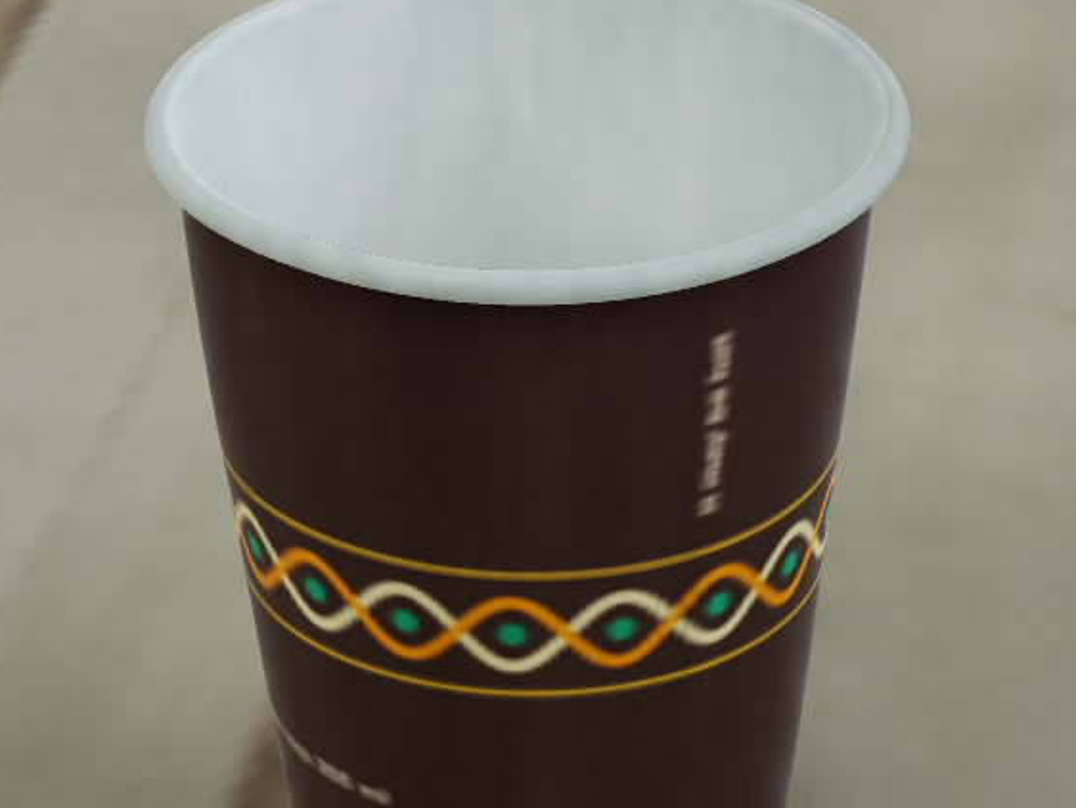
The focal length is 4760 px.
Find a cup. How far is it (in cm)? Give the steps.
Pixel: (619, 236)
Edges: (209, 380), (848, 380)
Span in the image = 848 - 209 = 639 px
Real span ≈ 7.4 cm
Distance = focal length × real span / span in the image = 4760 × 7.4 / 639 = 55.1 cm
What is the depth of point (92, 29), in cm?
84.1
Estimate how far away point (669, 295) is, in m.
0.526
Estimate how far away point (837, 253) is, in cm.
54.3
